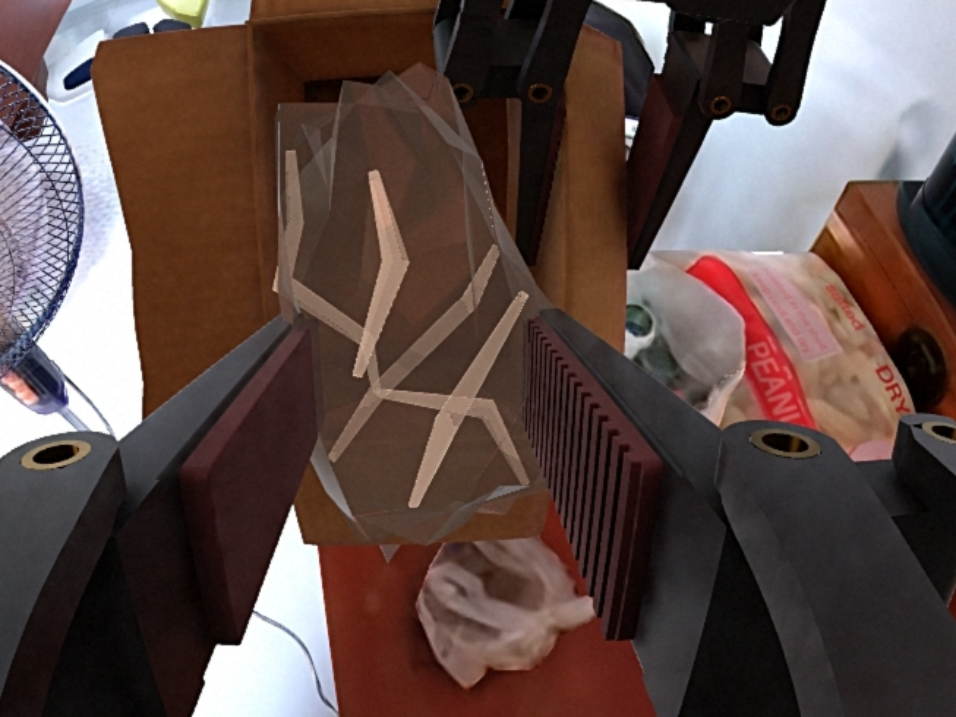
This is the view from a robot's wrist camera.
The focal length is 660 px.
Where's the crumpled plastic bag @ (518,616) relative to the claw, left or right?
right

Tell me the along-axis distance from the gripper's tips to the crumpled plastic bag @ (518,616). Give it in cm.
Roughly 10.7 cm.

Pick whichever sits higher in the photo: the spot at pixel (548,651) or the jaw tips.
The jaw tips are higher in the photo.

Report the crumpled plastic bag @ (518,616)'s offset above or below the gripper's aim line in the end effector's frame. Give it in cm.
Roughly 14.2 cm down.

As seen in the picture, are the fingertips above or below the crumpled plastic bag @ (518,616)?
In the picture, the fingertips are above the crumpled plastic bag @ (518,616).

